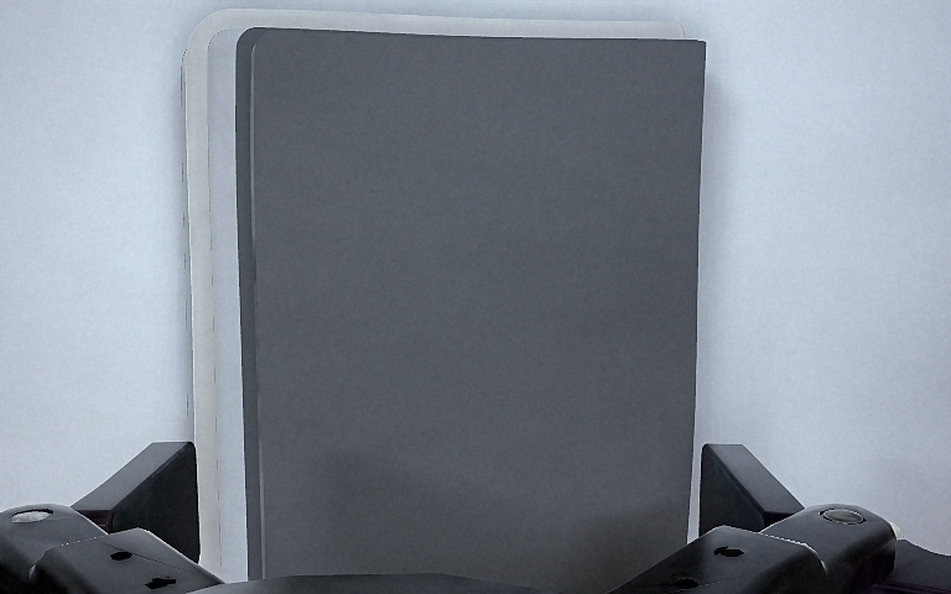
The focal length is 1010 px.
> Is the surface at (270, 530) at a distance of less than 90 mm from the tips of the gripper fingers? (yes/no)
Yes.
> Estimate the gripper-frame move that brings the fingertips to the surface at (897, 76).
90 mm right, 73 mm up, 35 mm forward.
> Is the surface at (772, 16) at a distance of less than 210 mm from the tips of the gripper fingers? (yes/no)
Yes.
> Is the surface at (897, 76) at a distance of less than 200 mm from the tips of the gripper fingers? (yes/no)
Yes.
